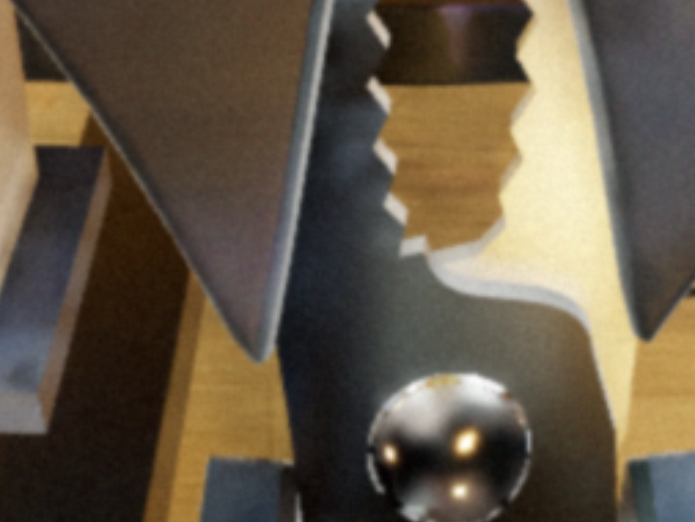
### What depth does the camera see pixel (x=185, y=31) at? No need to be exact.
About 9 cm

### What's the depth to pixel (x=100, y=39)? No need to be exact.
About 9 cm

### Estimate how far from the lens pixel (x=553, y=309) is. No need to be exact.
About 10 cm

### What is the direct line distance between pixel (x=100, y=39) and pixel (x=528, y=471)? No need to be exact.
About 4 cm

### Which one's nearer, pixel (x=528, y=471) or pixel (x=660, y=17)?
Pixel (x=660, y=17)

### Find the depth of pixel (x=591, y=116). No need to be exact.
About 10 cm

